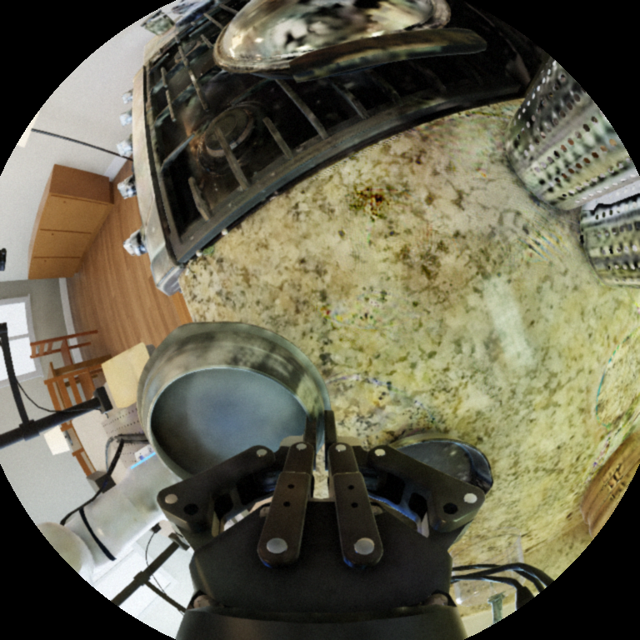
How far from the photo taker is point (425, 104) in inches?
6.32

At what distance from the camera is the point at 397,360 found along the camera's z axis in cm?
22.2

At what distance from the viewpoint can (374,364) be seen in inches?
9.01

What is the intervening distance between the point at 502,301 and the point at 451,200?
0.108 m

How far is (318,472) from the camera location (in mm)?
264

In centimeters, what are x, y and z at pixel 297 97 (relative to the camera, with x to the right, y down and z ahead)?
(-2.5, -24.4, 18.5)

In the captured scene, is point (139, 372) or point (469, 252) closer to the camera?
point (469, 252)

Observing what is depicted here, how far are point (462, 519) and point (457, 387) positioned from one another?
0.177 metres

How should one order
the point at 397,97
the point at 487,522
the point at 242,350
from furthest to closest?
the point at 487,522
the point at 397,97
the point at 242,350

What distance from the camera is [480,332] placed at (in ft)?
0.644

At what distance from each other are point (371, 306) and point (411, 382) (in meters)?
0.085

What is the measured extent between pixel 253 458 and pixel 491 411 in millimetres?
239

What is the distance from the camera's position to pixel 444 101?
0.154 meters

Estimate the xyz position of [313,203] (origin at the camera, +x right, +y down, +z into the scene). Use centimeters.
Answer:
(-0.6, -11.8, 22.5)

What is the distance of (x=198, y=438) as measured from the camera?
13.2 centimetres

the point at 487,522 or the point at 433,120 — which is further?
the point at 487,522

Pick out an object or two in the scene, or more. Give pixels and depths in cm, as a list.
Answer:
- steel utensil holder (533,157): 11.9 cm
- pan (347,57): 8.1 cm
- stovetop (234,208): 23.1 cm

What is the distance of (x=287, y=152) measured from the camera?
0.203m
